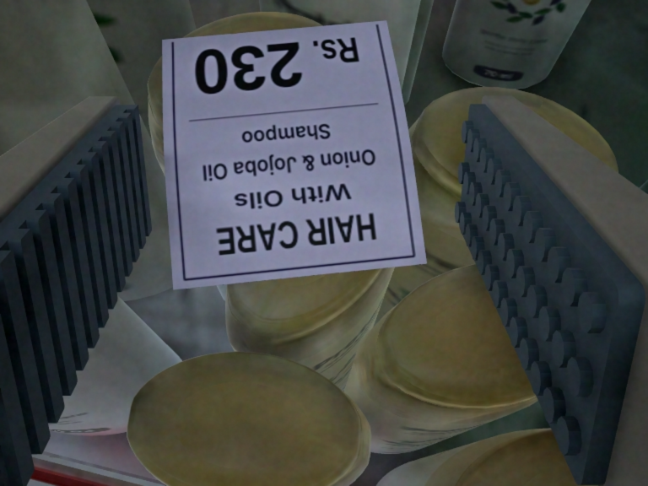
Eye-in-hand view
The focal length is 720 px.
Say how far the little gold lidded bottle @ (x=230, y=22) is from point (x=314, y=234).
approx. 4.5 cm
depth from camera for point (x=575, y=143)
approx. 8.0 cm
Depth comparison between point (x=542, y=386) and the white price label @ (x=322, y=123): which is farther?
the white price label @ (x=322, y=123)
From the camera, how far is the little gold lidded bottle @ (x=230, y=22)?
approx. 13.2 cm
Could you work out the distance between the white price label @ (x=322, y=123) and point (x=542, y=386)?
approx. 6.7 cm
